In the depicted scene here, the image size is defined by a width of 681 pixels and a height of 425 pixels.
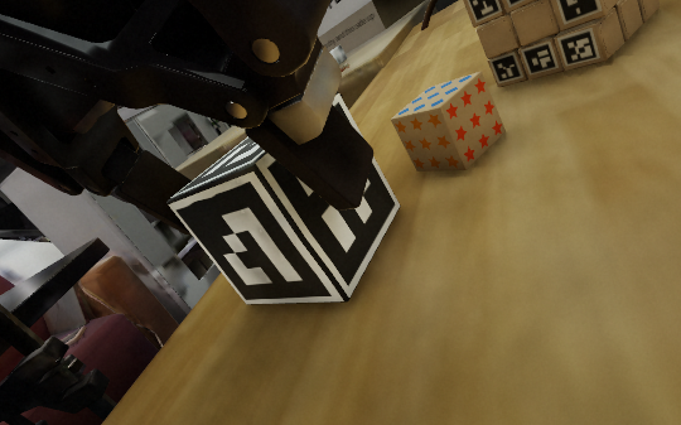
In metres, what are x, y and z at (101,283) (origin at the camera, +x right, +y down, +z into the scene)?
(-0.866, 0.255, 1.276)

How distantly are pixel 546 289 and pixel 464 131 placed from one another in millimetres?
84

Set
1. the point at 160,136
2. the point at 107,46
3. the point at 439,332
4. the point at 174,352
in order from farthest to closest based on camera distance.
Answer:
1. the point at 160,136
2. the point at 174,352
3. the point at 439,332
4. the point at 107,46

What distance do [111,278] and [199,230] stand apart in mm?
1409

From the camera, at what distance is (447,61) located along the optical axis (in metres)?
0.371

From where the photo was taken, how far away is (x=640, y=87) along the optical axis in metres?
0.153

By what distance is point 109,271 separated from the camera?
1.289 m

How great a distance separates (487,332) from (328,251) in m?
0.052

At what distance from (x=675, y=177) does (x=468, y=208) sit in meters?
0.053

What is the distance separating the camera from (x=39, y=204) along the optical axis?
1.474 m

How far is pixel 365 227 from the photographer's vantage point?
14.3 centimetres

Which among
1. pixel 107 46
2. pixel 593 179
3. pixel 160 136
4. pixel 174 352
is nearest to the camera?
pixel 107 46

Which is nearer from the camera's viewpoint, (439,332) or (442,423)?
(442,423)

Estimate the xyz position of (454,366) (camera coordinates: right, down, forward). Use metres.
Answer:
(0.025, 0.035, 0.090)

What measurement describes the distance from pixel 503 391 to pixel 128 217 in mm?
1706

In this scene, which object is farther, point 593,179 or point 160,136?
point 160,136

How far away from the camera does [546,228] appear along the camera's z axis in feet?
0.373

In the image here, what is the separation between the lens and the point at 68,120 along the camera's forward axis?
0.331 ft

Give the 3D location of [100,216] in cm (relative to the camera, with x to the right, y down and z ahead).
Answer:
(-95.9, 1.5, 140.5)

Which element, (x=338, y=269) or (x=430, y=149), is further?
(x=430, y=149)

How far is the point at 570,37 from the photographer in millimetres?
188

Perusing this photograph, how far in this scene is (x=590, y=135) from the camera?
0.142 metres

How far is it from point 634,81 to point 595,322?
121 millimetres
